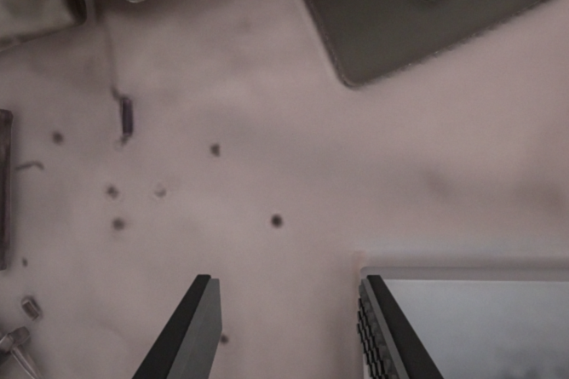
Operator: For the hand to aim right at the spot at <512, 320>, up or down according to its camera?
[a] up
[b] down
Robot: b
Operator: Say whether the arm needs to shift left or right to align with the spot at <512, 320>.
[a] right
[b] left
Robot: a
Operator: With 3 cm more along my pointing direction, would I still be short of the spot at <512, 320>?
[a] Yes
[b] No
Robot: b
Operator: my fingertips and the spot at <4, 35>, less than 9.8 cm apart?
[a] No
[b] Yes
Robot: a
